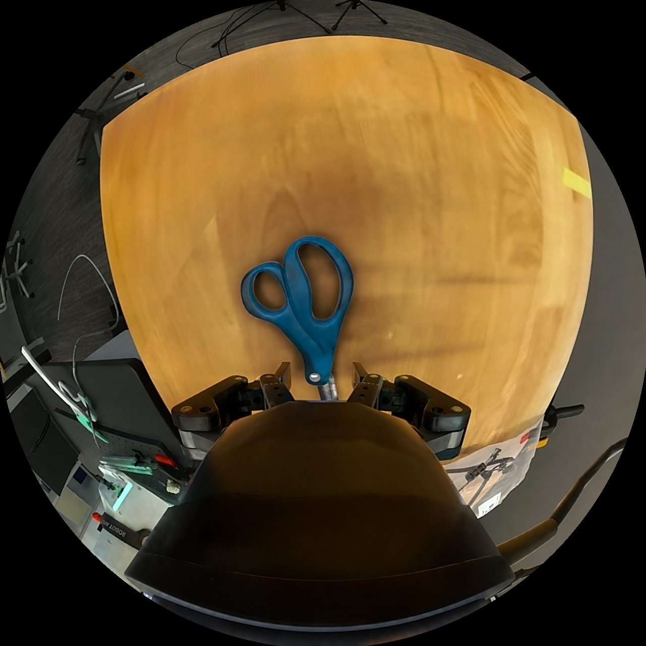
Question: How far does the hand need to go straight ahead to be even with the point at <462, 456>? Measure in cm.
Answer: 6.6 cm

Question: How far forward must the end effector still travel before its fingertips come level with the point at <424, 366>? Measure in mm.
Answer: 12 mm

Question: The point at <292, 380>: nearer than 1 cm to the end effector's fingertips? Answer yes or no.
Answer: no

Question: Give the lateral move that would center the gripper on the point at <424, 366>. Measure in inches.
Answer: right by 3.8 in

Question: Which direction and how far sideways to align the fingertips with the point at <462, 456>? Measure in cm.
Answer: right by 22.8 cm

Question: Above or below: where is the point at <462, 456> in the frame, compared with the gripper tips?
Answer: below

